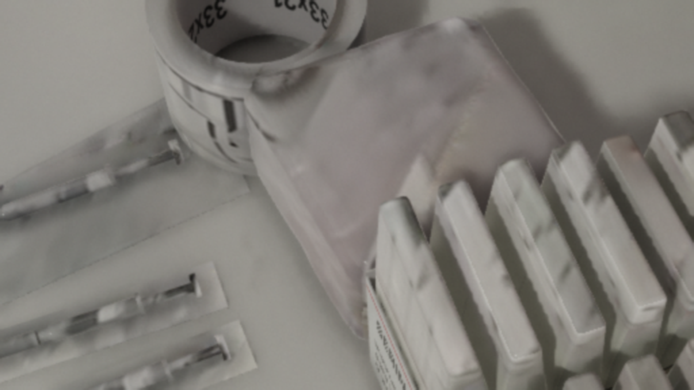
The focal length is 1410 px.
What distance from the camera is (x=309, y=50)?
63.9cm

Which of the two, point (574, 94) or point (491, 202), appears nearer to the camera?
point (491, 202)

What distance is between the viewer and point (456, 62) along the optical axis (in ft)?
2.06

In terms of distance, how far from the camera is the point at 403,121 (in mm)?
613

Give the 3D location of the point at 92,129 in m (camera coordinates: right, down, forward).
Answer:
(-0.129, -0.033, 0.715)

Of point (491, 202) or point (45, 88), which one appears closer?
point (491, 202)

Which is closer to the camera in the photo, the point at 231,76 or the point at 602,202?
the point at 602,202

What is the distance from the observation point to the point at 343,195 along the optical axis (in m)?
0.60

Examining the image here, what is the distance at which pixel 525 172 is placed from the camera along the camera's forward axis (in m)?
0.52

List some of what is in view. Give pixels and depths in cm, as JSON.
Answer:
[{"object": "wrapped syringe", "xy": [183, 290], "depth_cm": 65.8}]

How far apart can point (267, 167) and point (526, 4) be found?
0.18 m

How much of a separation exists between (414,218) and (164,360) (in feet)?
0.59

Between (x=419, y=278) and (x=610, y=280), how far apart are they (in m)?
0.07

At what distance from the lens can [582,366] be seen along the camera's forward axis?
51.5cm

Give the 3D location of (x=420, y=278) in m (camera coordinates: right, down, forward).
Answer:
(0.026, 0.029, 0.498)

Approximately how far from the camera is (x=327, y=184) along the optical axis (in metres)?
0.60

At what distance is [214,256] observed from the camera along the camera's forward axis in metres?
0.68

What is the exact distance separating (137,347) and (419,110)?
0.17m
